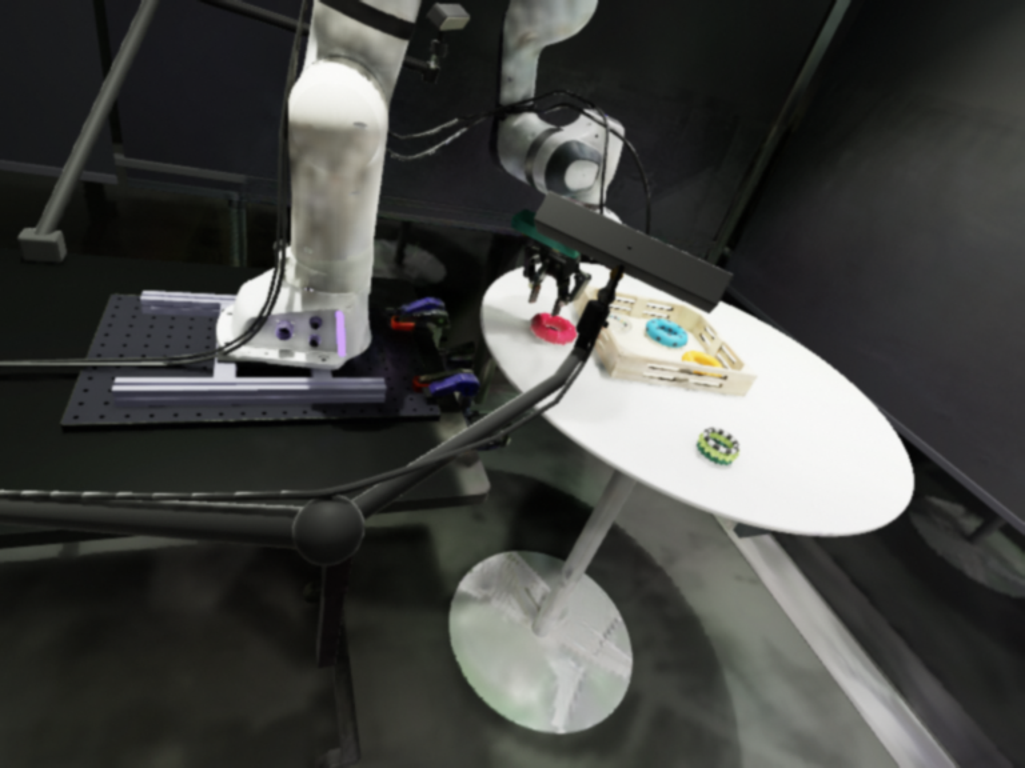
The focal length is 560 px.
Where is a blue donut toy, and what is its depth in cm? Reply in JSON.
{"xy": [671, 331], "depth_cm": 124.2}
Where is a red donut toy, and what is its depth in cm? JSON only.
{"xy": [565, 338], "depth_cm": 106.4}
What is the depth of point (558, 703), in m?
1.584
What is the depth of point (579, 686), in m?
1.643
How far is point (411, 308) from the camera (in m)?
1.006
